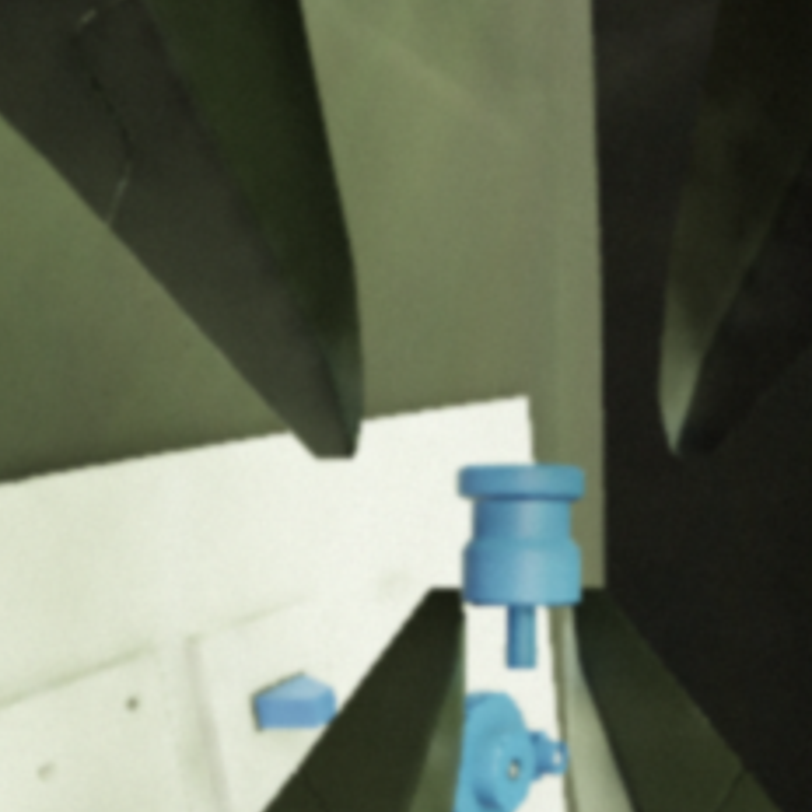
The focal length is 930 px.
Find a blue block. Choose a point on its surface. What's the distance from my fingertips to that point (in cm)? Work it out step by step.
Where the fingertips would meet: pixel (522, 605), depth ≈ 11.1 cm
Blue block: pixel (295, 698), depth ≈ 25.2 cm
Ahead = object depth − fingertip depth = 25.2 − 11.1 = 14.1 cm
Right of the fingertips ≈ -6.0 cm
Down from the fingertips ≈ 3.9 cm
Straight-line distance = √(ahead² + right² + down²) = √(14.1² + (-6.0)² + 3.9²) = 15.8 cm
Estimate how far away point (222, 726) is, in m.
0.244
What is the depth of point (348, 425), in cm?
8.5
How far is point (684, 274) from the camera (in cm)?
8.2
